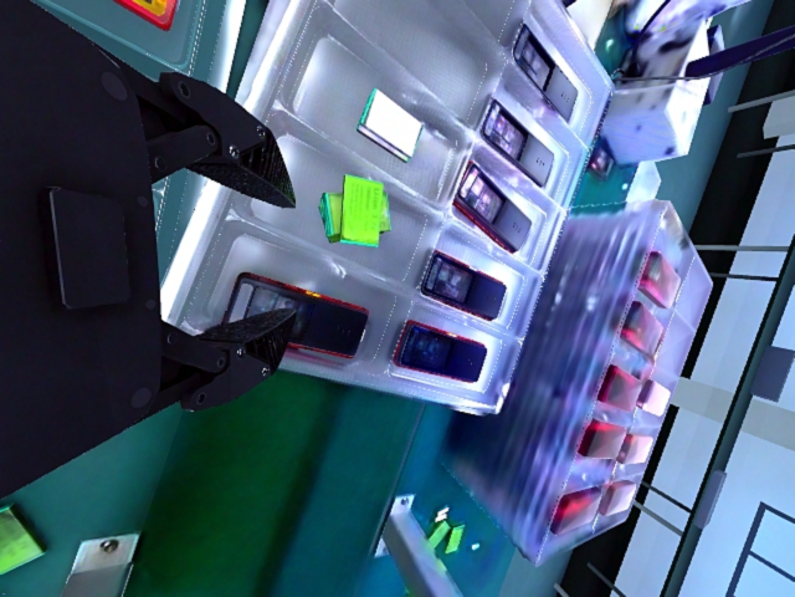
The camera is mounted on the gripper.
What 3D move, in the hand's own frame, puts the fingertips on pixel [163, 472]? Measure in cm. Round it.
=> left 16 centimetres, then down 21 centimetres, then forward 3 centimetres
What 3D move, in the hand's own frame, puts the fingertips on pixel [379, 296]? Measure in cm. Round it.
=> right 5 centimetres, then down 4 centimetres, then forward 9 centimetres
What 3D move, in the hand's own frame, puts the fingertips on pixel [574, 230]? Measure in cm. Round it.
=> right 32 centimetres, then up 5 centimetres, then forward 25 centimetres
